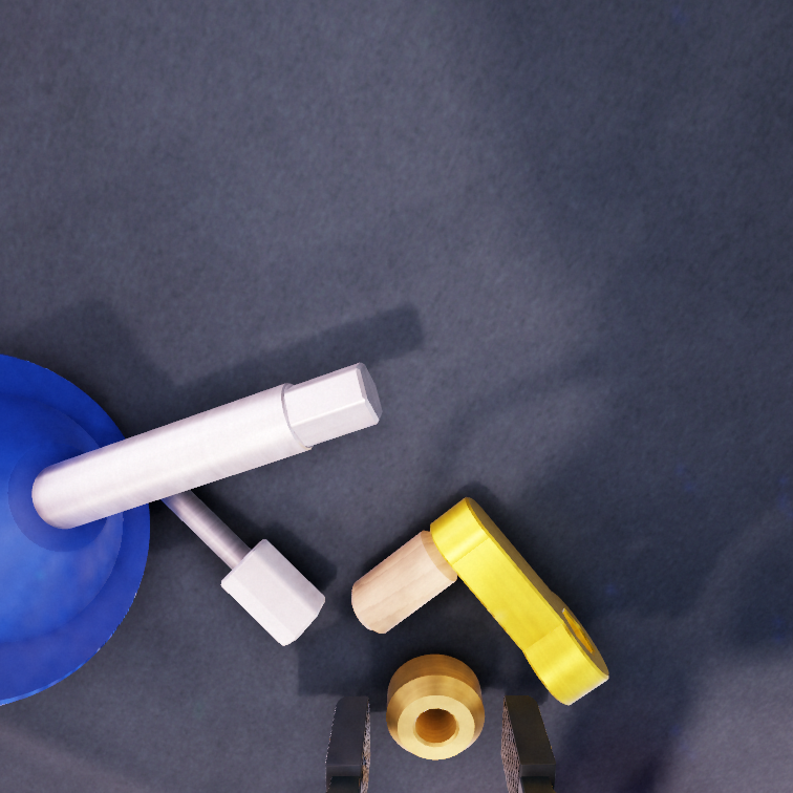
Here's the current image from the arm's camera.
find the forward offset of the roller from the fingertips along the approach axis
10 mm
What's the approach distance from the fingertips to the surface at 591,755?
14 mm
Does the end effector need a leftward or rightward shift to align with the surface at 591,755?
right
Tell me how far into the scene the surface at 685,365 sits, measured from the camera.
112 mm
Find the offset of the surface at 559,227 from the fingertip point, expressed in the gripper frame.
right 27 mm / up 124 mm / forward 14 mm
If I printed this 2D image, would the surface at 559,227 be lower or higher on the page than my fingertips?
higher
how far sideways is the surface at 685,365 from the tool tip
right 60 mm
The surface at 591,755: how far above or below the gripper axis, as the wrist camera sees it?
down 22 mm
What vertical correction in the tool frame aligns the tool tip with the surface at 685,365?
up 92 mm
